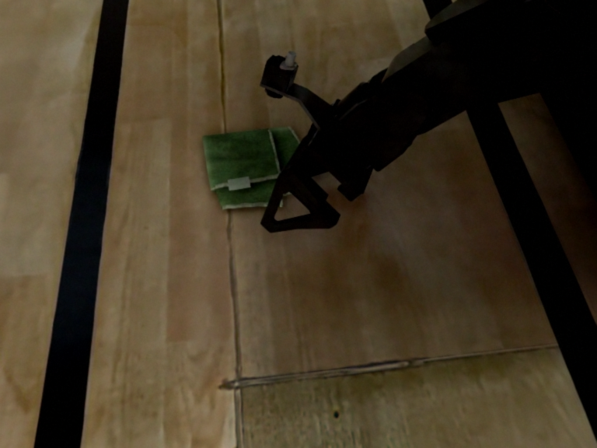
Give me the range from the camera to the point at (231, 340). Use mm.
569
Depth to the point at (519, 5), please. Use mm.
402
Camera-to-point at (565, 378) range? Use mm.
533
